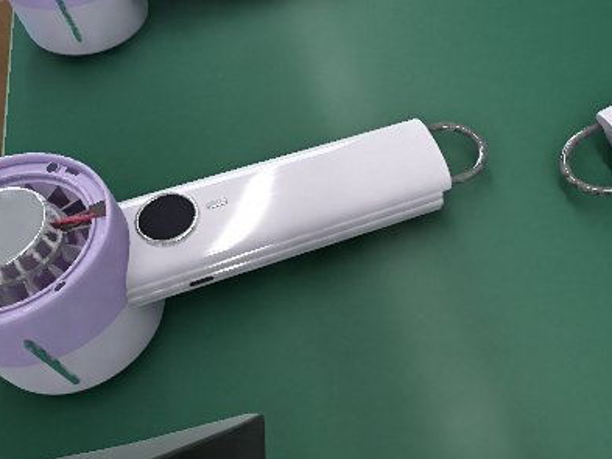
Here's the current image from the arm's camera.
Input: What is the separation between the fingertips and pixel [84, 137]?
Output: 255 mm
